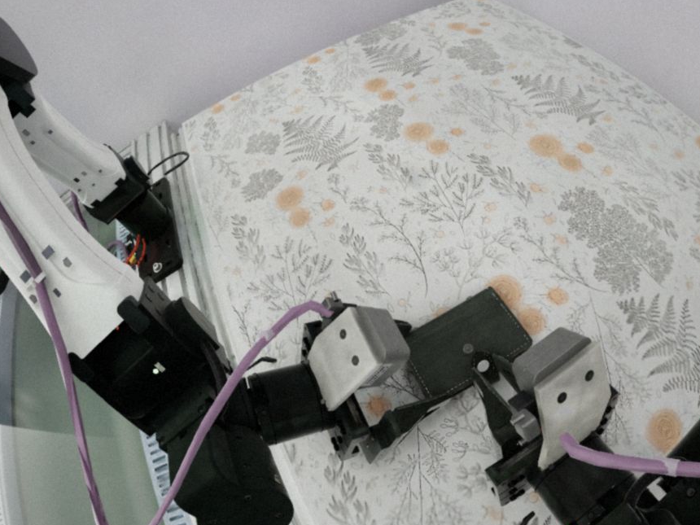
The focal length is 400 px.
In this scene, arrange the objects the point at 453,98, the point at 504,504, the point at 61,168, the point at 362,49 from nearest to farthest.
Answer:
the point at 504,504
the point at 61,168
the point at 453,98
the point at 362,49

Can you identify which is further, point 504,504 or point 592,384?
point 504,504

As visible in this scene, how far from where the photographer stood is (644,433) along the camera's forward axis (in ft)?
0.863

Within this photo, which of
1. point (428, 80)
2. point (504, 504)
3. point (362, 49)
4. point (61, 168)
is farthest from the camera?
point (362, 49)

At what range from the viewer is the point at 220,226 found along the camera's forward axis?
1.691ft

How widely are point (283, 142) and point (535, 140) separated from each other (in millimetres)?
360

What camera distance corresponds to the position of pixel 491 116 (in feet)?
1.637

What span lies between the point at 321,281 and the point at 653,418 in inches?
14.50

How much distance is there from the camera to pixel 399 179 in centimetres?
47.9

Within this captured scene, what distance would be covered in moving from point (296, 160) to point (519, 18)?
537 millimetres

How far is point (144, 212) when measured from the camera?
0.486 m

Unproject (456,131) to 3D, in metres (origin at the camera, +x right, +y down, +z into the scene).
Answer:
(0.142, -0.176, 0.499)

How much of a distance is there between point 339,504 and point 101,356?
0.234 metres

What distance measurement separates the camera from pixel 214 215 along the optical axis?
530 millimetres

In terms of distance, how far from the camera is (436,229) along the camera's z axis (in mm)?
428

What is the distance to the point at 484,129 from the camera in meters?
0.490

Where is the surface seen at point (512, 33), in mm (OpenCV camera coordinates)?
(297, -421, 601)

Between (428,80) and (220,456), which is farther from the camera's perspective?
(428,80)

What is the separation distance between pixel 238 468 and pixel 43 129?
0.309 m

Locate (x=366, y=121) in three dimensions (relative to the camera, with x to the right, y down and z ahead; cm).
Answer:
(2.4, -20.5, 55.1)

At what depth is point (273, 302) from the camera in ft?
1.421

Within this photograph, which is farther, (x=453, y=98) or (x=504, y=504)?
(x=453, y=98)

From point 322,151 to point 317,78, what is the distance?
0.203 metres
